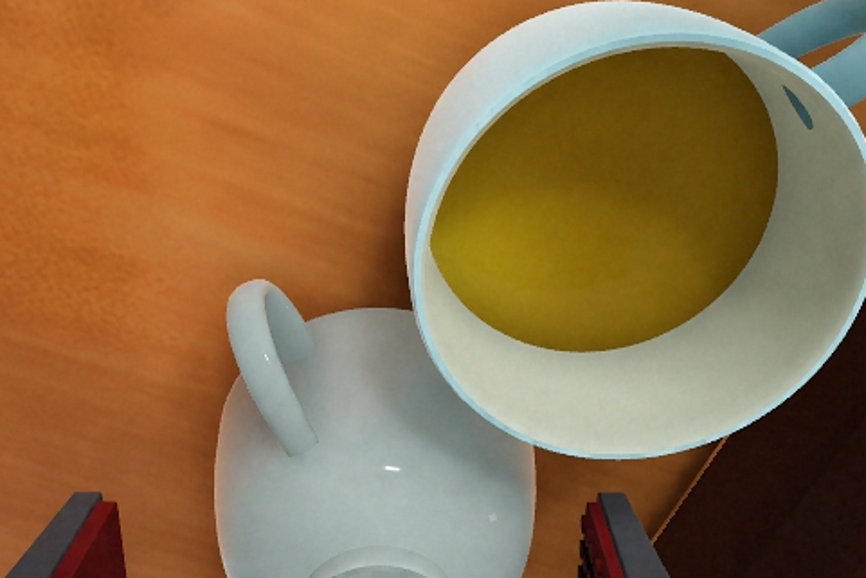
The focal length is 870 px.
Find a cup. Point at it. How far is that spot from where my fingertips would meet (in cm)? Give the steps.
Where the fingertips would meet: at (355, 515), depth ≈ 16.2 cm
Cup: at (582, 285), depth ≈ 14.3 cm
Ahead = object depth - fingertip depth = 14.3 - 16.2 = -1.9 cm
Right of the fingertips ≈ 3.9 cm
Down from the fingertips ≈ -4.4 cm
Straight-line distance = √(ahead² + right² + down²) = √((-1.9)² + 3.9² + (-4.4)²) = 6.2 cm
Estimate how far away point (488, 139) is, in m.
0.132
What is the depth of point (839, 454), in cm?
14.4
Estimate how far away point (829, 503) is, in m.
0.143
